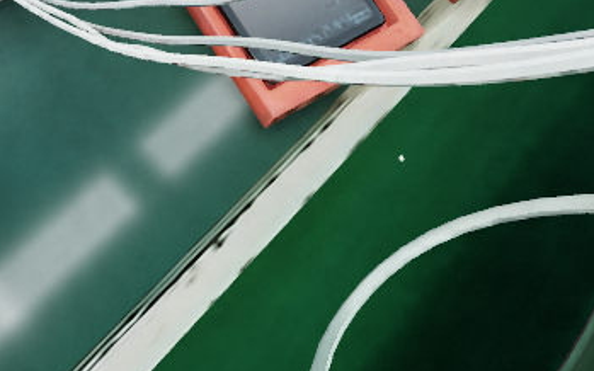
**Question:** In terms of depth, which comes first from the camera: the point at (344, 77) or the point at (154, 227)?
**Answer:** the point at (344, 77)

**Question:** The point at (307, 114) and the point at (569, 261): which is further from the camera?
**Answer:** the point at (569, 261)

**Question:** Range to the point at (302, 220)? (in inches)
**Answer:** around 21.5 inches

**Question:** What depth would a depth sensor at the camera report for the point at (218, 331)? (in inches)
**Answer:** around 19.1 inches

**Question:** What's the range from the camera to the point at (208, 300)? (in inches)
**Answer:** around 18.9 inches

